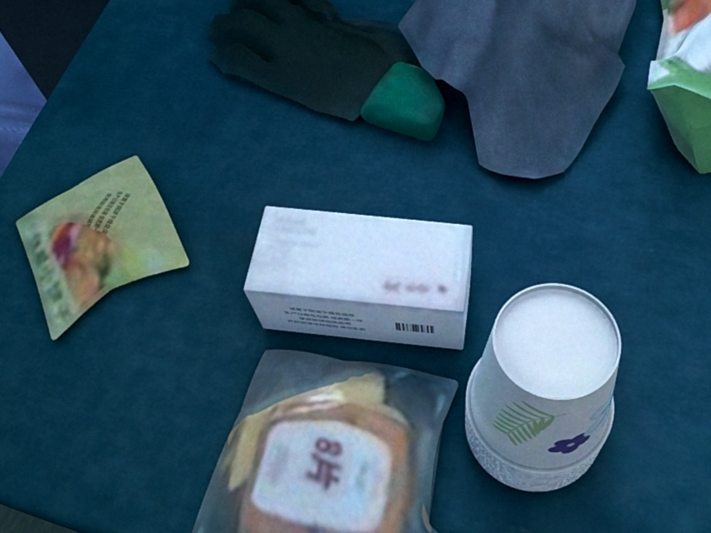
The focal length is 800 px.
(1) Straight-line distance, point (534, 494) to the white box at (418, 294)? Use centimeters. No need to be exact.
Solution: 13
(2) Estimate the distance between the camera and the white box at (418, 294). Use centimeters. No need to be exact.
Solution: 46
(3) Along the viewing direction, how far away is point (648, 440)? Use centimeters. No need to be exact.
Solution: 46
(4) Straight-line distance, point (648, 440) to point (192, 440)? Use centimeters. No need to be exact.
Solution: 27
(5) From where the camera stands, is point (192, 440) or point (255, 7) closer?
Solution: point (192, 440)
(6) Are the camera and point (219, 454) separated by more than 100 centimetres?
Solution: no
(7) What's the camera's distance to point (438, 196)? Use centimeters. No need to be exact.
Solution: 56
